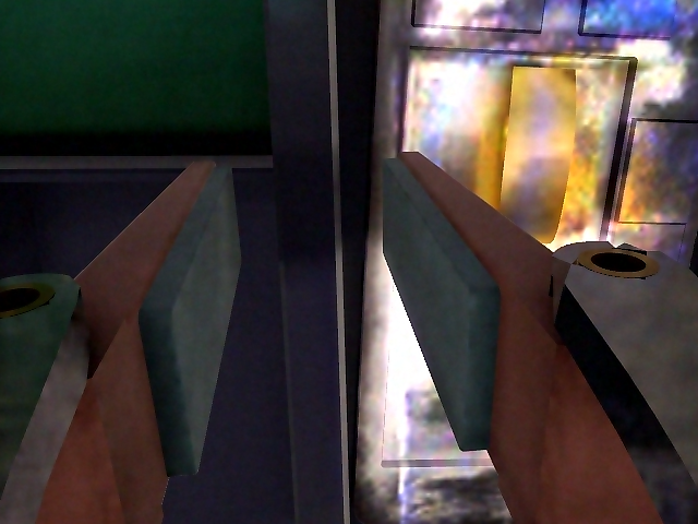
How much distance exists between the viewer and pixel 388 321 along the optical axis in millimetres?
132

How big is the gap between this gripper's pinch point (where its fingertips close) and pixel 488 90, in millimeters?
46

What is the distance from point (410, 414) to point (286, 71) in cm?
8.4

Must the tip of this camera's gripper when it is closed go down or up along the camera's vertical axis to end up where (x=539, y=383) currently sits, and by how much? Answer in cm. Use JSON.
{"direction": "down", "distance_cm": 1.9}

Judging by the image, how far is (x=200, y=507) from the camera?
180mm

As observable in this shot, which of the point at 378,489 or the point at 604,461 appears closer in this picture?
the point at 604,461

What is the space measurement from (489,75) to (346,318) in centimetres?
6.2

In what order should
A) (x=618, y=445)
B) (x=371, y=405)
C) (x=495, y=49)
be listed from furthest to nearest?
(x=371, y=405) → (x=495, y=49) → (x=618, y=445)

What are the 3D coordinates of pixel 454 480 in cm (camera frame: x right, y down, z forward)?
(2.6, 5.5, 14.6)

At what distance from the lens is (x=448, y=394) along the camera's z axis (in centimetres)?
6.7

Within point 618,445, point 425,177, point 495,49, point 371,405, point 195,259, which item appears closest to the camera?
point 618,445

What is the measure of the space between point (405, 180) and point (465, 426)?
4.4 centimetres

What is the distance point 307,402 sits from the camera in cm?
12.4

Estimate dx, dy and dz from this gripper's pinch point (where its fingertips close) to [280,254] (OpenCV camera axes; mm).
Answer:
(-6, 8, 3)

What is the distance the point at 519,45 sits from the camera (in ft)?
0.383

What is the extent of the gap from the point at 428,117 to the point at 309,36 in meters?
0.032

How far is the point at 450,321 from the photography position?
64 mm

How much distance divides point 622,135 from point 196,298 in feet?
0.329

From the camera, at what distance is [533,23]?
0.115 metres

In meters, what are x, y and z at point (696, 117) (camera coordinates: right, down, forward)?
(0.074, -0.031, 0.124)

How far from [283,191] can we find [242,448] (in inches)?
3.81

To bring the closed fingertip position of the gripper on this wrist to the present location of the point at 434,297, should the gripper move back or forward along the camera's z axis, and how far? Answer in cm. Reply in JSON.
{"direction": "back", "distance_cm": 4.0}

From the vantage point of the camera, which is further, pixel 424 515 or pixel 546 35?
pixel 424 515

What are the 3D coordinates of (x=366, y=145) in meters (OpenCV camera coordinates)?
(0.004, -0.025, 0.126)

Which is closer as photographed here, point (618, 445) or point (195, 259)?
point (618, 445)

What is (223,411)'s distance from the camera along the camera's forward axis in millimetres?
171

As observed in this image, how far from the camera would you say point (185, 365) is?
59mm
